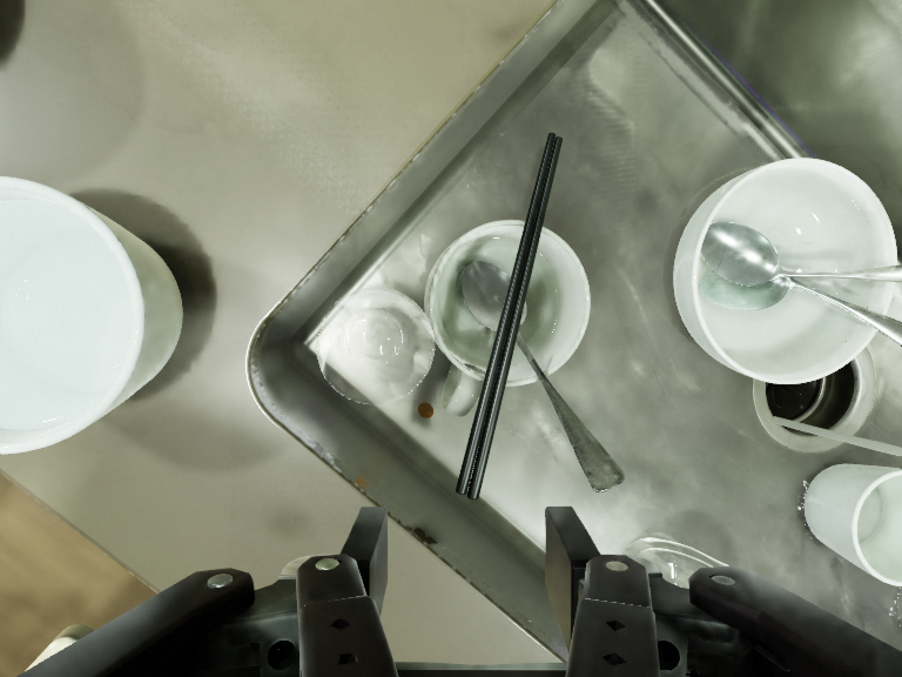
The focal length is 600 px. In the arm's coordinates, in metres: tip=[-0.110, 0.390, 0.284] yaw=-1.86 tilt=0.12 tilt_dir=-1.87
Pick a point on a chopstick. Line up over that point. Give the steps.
Chopstick: at (472, 494)
Going straight down, the gripper lands at: (407, 388)
Error right in the picture ≈ 0.038 m
Error up in the picture ≈ -0.060 m
Picture right, in the arm's axes = (cos(yaw), sin(yaw)) = (cos(-1.86), sin(-1.86)) = (-0.285, -0.958)
Picture up, in the arm's axes = (-sin(yaw), cos(yaw)) = (0.958, -0.285)
Move = error right × picture right + error up × picture up = 0.038 × (-0.285, -0.958) + (-0.060) × (0.958, -0.285) = (-0.068, -0.019) m
Goal = tip + move = (-0.110, 0.390) + (-0.068, -0.019) = (-0.178, 0.371) m
Length of the move = √((-0.068)² + (-0.019)²) = 0.071 m
Lined up to begin with (within 0.02 m)? 0.071 ≥ 0.02, so no
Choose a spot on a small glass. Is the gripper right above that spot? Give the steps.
Small glass: at (368, 362)
Going straight down, the gripper lands at: (407, 388)
Error right in the picture ≈ -0.030 m
Error up in the picture ≈ 0.021 m
Picture right, in the arm's axes = (cos(yaw), sin(yaw)) = (cos(-1.86), sin(-1.86)) = (-0.285, -0.958)
Picture up, in the arm's axes = (-sin(yaw), cos(yaw)) = (0.958, -0.285)
Move = error right × picture right + error up × picture up = -0.030 × (-0.285, -0.958) + 0.021 × (0.958, -0.285) = (0.029, 0.023) m
Goal = tip + move = (-0.110, 0.390) + (0.029, 0.023) = (-0.081, 0.413) m
Length of the move = √(0.029² + 0.023²) = 0.037 m
Lined up (within 0.02 m)? 0.037 ≥ 0.02, so no
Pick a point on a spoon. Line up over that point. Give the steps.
Spoon: at (892, 326)
Going straight down, the gripper lands at: (407, 388)
Error right in the picture ≈ 0.356 m
Error up in the picture ≈ 0.048 m
Picture right, in the arm's axes = (cos(yaw), sin(yaw)) = (cos(-1.86), sin(-1.86)) = (-0.285, -0.958)
Picture up, in the arm's axes = (-sin(yaw), cos(yaw)) = (0.958, -0.285)
Move = error right × picture right + error up × picture up = 0.356 × (-0.285, -0.958) + 0.048 × (0.958, -0.285) = (-0.055, -0.355) m
Goal = tip + move = (-0.110, 0.390) + (-0.055, -0.355) = (-0.165, 0.035) m
Length of the move = √((-0.055)² + (-0.355)²) = 0.359 m
Lined up to begin with (within 0.02 m)? 0.359 ≥ 0.02, so no
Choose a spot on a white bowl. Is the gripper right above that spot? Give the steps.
White bowl: at (756, 222)
Going straight down, the gripper lands at: (407, 388)
Error right in the picture ≈ 0.257 m
Error up in the picture ≈ 0.125 m
Picture right, in the arm's axes = (cos(yaw), sin(yaw)) = (cos(-1.86), sin(-1.86)) = (-0.285, -0.958)
Picture up, in the arm's axes = (-sin(yaw), cos(yaw)) = (0.958, -0.285)
Move = error right × picture right + error up × picture up = 0.257 × (-0.285, -0.958) + 0.125 × (0.958, -0.285) = (0.047, -0.282) m
Goal = tip + move = (-0.110, 0.390) + (0.047, -0.282) = (-0.063, 0.108) m
Length of the move = √(0.047² + (-0.282)²) = 0.286 m
Lined up (within 0.02 m)? 0.286 ≥ 0.02, so no
